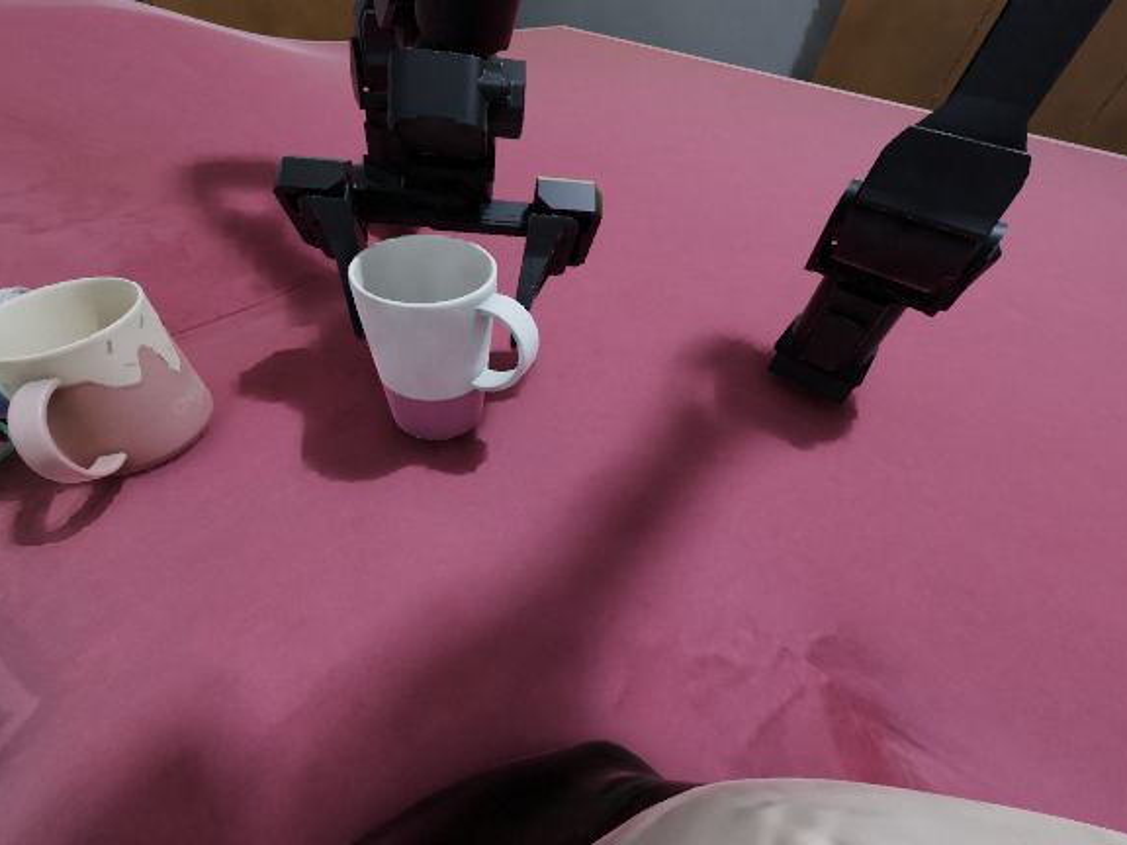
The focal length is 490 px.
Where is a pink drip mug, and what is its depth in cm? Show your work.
Position in the image: (98, 368)
Edges: (36, 289), (140, 469)
Apparent span = sqrt((140 - 36)**2 + (469 - 289)**2) = 208 px
Real span ~ 11.7 cm
Distance from the camera = focal length * real span / apparent span = 490 * 11.7 / 208 = 27.6 cm
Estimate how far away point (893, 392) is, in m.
0.394
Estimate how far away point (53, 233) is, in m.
0.442
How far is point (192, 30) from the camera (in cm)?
72.9
